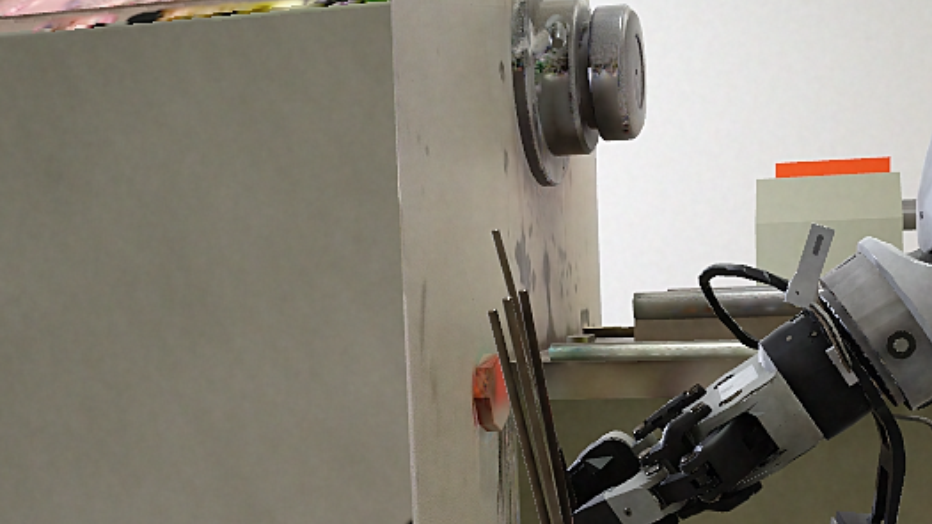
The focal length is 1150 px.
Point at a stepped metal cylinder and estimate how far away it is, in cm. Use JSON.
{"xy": [618, 84], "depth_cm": 100.4}
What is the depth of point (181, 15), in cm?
73.3
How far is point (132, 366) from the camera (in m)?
0.762
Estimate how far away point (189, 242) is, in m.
0.744
